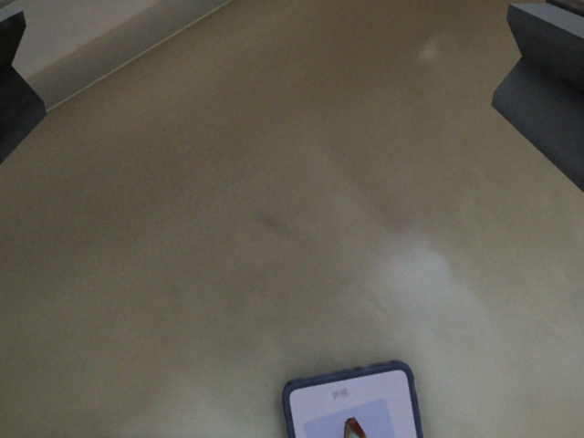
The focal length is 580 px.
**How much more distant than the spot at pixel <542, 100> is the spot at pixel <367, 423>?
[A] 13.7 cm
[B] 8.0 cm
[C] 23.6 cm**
C

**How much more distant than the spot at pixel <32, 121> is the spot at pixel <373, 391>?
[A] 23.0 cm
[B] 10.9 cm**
A

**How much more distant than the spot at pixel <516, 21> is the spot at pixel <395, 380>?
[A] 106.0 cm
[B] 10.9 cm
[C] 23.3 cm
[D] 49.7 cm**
C

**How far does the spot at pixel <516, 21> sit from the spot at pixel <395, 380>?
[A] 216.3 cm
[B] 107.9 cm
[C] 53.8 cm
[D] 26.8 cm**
D

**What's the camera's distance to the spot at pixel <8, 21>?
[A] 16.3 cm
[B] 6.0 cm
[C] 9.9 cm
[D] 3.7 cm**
C

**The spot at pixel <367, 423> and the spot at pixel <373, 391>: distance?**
1.9 cm

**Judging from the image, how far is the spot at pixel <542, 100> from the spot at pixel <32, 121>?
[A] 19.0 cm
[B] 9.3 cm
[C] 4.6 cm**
B

